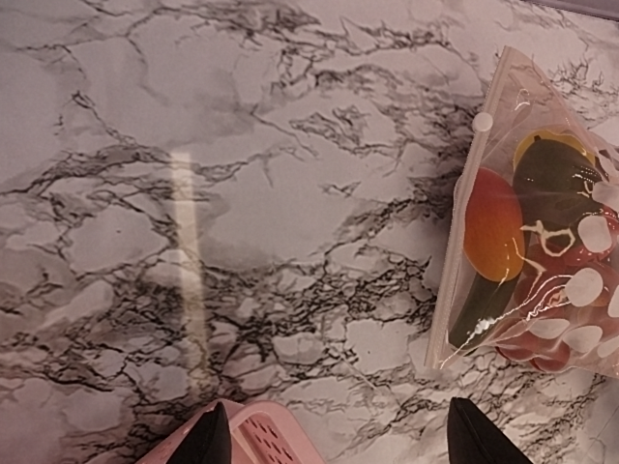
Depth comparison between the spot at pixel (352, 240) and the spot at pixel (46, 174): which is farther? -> The spot at pixel (352, 240) is the farther one.
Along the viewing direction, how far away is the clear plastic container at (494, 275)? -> It's roughly 0.31 m from the lens.
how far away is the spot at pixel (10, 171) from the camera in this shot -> The depth is 0.27 m.
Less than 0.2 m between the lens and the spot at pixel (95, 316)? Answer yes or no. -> no
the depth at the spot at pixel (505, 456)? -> Depth: 0.07 m.
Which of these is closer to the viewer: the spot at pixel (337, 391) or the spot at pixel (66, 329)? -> Pretty sure it's the spot at pixel (66, 329).
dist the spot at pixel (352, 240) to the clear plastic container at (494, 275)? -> Roughly 0.11 m.
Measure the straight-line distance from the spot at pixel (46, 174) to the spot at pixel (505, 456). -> roughly 0.29 m
